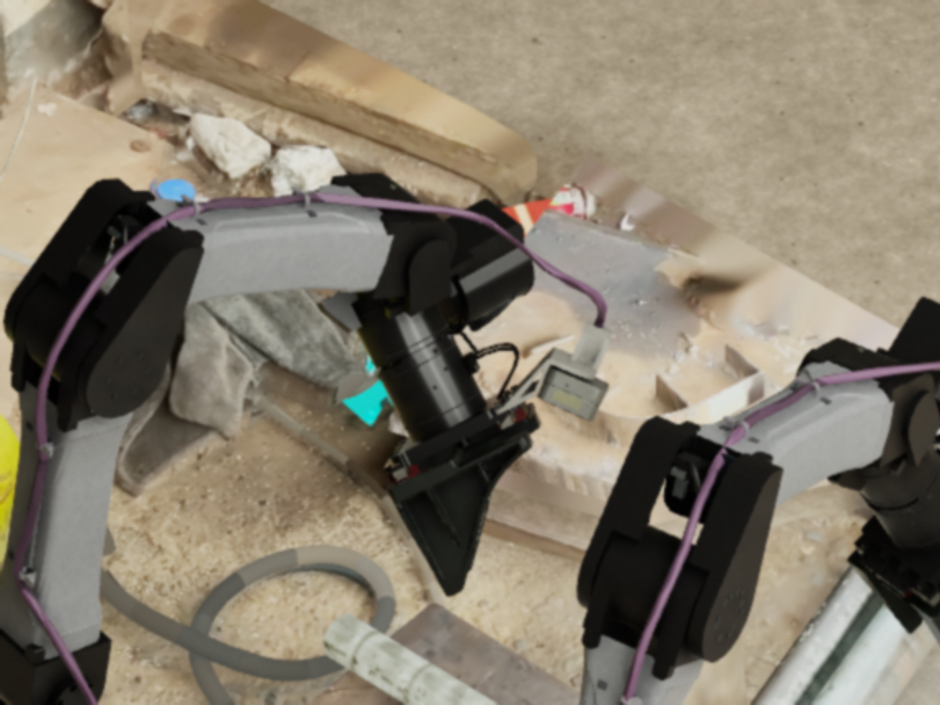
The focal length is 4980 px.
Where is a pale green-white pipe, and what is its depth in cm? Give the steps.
Position in the image: (413, 682)
Edges: (394, 696), (418, 656)
Size in the image = sqrt((418 - 394)^2 + (696 - 656)^2) = 47 px
True size: about 3.2 cm
Depth = focal length * true size / size in the image = 4980 * 3.2 / 47 = 339.1 cm
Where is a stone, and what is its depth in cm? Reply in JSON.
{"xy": [235, 162], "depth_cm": 392.0}
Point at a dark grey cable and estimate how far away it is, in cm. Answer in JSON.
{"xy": [376, 575], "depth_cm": 360.1}
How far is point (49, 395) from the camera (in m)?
3.165
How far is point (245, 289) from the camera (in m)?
3.203
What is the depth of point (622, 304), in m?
3.720
